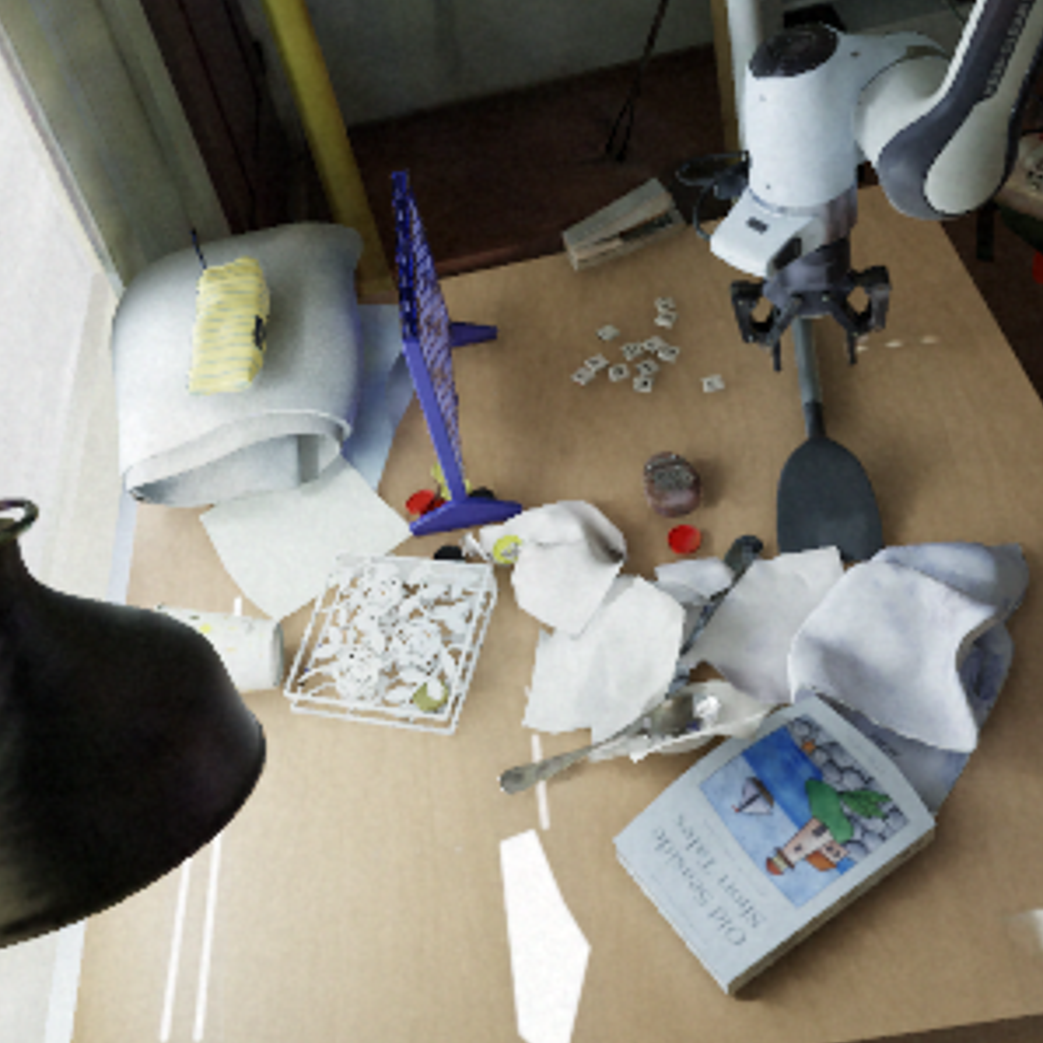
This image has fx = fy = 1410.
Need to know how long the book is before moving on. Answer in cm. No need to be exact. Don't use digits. twenty centimetres
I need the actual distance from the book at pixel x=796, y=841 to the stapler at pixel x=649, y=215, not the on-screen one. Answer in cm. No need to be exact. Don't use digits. seventy-five centimetres
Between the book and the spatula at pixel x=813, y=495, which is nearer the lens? the book
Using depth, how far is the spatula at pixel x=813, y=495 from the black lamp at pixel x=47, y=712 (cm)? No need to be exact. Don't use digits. eighty-six centimetres
